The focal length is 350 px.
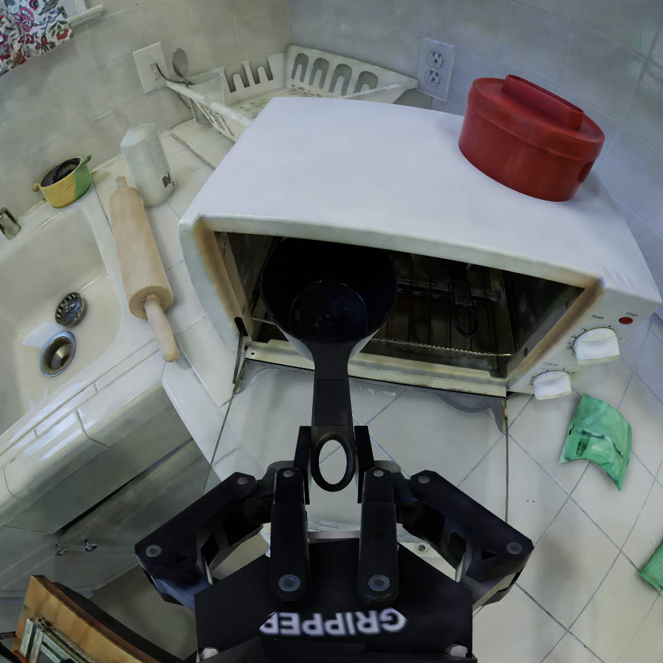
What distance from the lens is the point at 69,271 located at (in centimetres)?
64.3

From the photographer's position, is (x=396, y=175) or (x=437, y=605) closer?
(x=437, y=605)

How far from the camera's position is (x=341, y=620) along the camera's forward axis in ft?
0.238

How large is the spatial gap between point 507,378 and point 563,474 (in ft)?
0.442

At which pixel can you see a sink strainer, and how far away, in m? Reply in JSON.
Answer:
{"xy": [74, 297], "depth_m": 0.667}

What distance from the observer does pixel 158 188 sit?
0.513 m

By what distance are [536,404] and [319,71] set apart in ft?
2.695

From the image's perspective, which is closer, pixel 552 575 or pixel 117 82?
pixel 552 575

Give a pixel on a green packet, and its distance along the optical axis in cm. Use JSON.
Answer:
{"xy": [605, 430], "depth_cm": 30.2}

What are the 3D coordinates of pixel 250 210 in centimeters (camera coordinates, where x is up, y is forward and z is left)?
(7.7, 20.9, 5.2)

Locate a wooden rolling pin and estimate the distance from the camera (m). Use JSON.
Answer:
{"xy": [151, 293], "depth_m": 0.379}

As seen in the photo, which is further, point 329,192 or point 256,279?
point 256,279

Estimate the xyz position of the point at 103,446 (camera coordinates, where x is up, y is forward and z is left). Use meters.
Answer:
(-0.147, 0.361, 0.289)

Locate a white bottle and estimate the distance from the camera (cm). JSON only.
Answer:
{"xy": [135, 153], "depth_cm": 43.9}

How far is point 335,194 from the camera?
217mm

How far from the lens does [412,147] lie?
0.255 metres

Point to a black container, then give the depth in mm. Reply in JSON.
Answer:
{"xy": [317, 323], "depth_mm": 255}

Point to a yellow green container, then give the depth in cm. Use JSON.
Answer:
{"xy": [78, 189], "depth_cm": 54.6}

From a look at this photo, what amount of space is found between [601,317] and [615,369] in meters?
0.257

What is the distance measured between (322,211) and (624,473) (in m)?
0.429

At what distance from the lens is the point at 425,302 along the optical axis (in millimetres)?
391

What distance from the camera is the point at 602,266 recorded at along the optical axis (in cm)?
19.0

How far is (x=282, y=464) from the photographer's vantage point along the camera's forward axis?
0.493 feet
